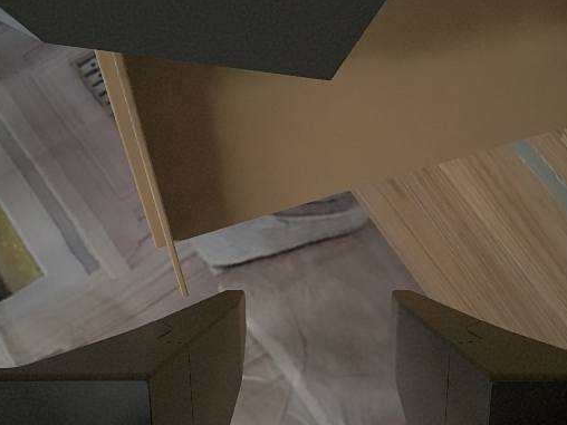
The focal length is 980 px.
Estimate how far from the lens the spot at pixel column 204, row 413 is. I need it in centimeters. roughly 16.3cm
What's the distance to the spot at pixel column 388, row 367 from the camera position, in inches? roughly 29.0in
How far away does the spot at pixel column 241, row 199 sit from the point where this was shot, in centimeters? roughly 29.4cm
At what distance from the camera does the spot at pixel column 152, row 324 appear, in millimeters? roughly 165mm
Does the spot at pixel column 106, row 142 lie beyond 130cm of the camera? nope
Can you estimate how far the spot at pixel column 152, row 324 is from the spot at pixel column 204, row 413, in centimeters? roughly 1.7cm
